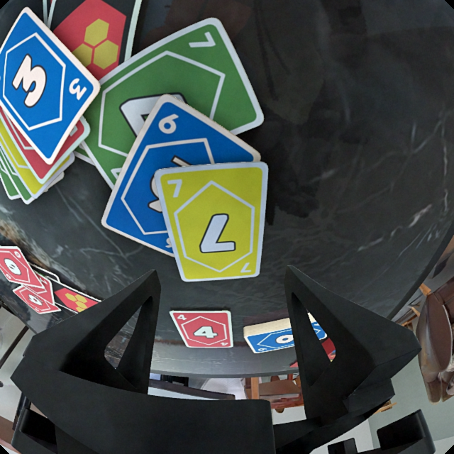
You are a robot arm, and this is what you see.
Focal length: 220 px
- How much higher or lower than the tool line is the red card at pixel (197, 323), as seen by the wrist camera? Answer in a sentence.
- The vertical component of the red card at pixel (197, 323)'s offset from the gripper axis, in the wrist image, is 96 mm down.
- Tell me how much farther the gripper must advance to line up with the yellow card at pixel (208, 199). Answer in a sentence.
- The forward distance from the fingertips along the gripper's axis to the yellow card at pixel (208, 199) is 16 mm.
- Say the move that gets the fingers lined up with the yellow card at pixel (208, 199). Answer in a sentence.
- Centering the claw on the yellow card at pixel (208, 199) means moving it 6 mm to the left and 38 mm up.
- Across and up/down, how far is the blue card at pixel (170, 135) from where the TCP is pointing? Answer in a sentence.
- The alignment correction needed for the blue card at pixel (170, 135) in the gripper's own frame is 22 mm to the left and 72 mm up.
